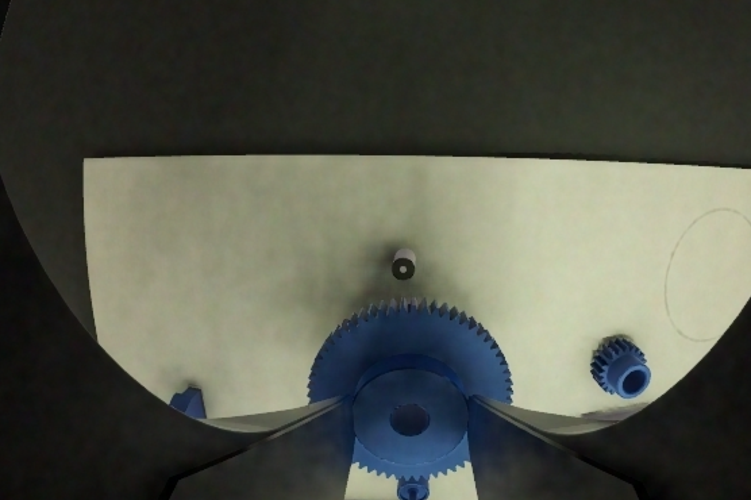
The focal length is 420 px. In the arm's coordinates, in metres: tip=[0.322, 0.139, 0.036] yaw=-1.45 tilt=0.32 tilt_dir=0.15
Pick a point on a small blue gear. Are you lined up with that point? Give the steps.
Small blue gear: pixel (624, 362)
Spot straight below the gripper: (410, 346)
Offset right in the picture ≈ 0.083 m
Offset up in the picture ≈ -0.005 m
Picture right, in the arm's axes = (cos(yaw), sin(yaw)) = (cos(-1.45), sin(-1.45)) = (0.121, -0.993)
Picture up, in the arm's axes = (-sin(yaw), cos(yaw)) = (0.993, 0.121)
Move = offset right * picture right + offset up * picture up = 0.083 * (0.121, -0.993) + (-0.005) * (0.993, 0.121) = (0.005, -0.083) m
New position = tip + move = (0.322, 0.139) + (0.005, -0.083) = (0.327, 0.056) m
Distance to move = sqrt(0.005^2 + (-0.083)^2) = 0.083 m
Lined up (within 0.02 m)? 0.083 >= 0.02, so no
